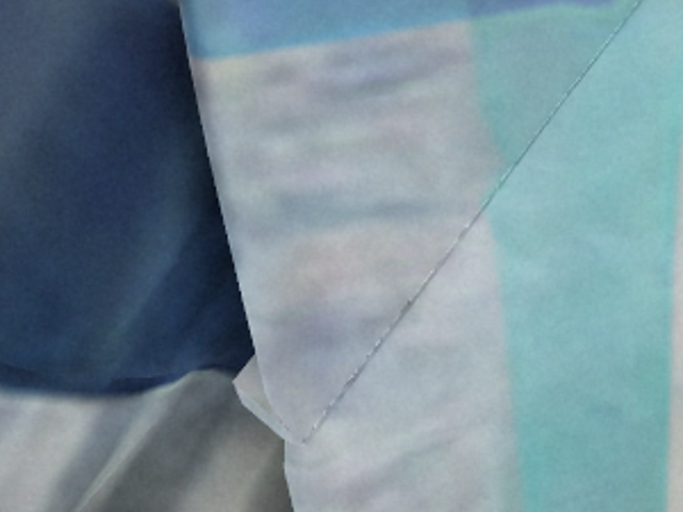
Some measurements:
Q: what's the real distance the point at (64,58) to the point at (194,365)
Answer in millimetres. Return JSON.
A: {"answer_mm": 42}
Q: The point at (495,465) is how far from the camera in millimetres? Return JSON.
A: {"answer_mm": 148}
Q: Distance of the point at (171,58) from the lens in millimetres? Return JSON.
A: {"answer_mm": 124}
Q: Please tell me the depth of the point at (490,203) as seen from the camera. Answer in millimetres. Return JSON.
A: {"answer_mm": 130}
Q: If you stretched a string from the point at (499,287) straight to the point at (171,58), how long would it be in millimetres? Return JSON.
A: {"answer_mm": 41}
Q: how far away is the point at (495,465) from the point at (146,335)
Answer in millimetres. Return JSON.
A: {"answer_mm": 42}
Q: I need to know which of the point at (64,58) and the point at (194,365) is farther from the camera. Return JSON.
A: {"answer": "point at (194,365)"}
Q: What's the camera's distance to the point at (499,287) in millimetres? Return JSON.
A: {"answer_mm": 136}
